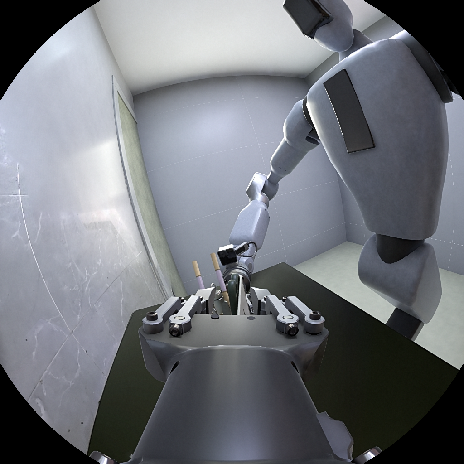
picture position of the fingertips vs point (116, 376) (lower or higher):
Higher.
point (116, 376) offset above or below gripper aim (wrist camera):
Down 26.7 centimetres.
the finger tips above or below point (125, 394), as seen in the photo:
Above.
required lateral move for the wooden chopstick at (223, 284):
Left.
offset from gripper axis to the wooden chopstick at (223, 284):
Left 1.5 centimetres and down 2.1 centimetres.
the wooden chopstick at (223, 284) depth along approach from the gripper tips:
9.7 centimetres.
